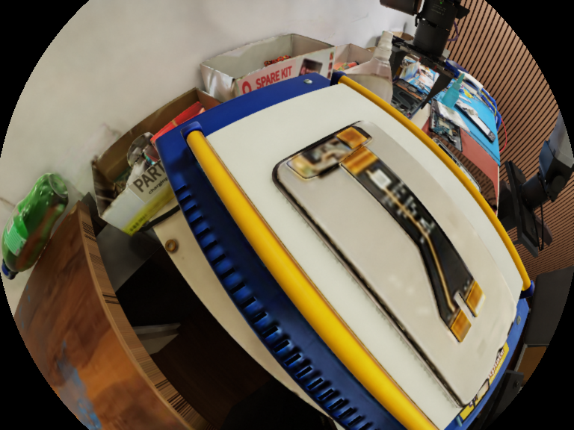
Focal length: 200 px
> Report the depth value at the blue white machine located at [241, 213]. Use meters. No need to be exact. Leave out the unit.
0.08
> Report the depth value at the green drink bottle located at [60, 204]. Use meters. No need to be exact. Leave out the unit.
0.11
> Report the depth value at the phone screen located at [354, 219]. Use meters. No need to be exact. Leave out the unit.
0.08
